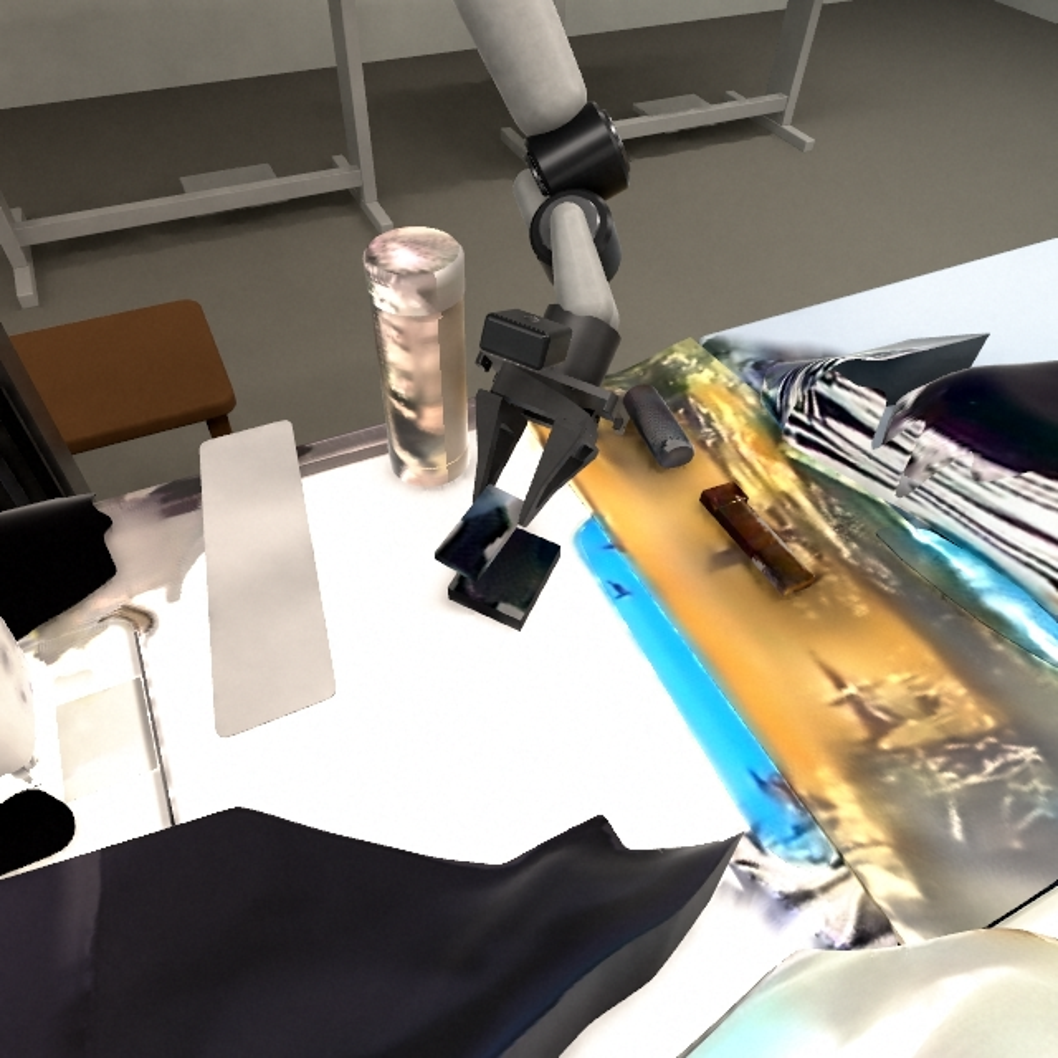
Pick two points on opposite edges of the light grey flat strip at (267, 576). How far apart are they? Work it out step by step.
Physical size ≈ 7.6 cm
Endpoints: (207, 587), (315, 568)
Apparent size = √((315 - 207)² + (587 - 568)²) = 110 px
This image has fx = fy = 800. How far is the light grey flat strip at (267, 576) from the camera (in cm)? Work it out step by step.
Distance = focal length · physical size / apparent size = 800 · 7.6 / 110 = 55.3 cm
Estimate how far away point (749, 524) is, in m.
0.630
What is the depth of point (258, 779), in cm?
47.8
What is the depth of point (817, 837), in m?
0.465
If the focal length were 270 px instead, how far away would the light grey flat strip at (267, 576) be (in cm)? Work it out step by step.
Distance = focal length · physical size / apparent size = 270 · 7.6 / 110 = 18.7 cm
